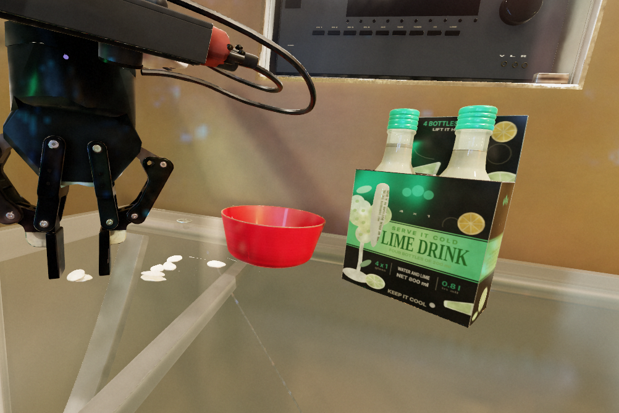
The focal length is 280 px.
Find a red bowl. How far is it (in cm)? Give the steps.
Location: (281, 243)
Edge pixels: (224, 232), (317, 241)
Size in the image = √((317 - 224)² + (241 - 232)²) = 93 px
Actual size ≈ 10.0 cm
Depth = focal length × actual size / size in the image = 280 × 10.0 / 93 = 30.1 cm
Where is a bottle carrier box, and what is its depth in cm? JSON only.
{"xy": [453, 258], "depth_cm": 21.5}
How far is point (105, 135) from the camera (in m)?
0.209
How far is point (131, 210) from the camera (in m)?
0.226
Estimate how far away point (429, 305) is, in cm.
22.9
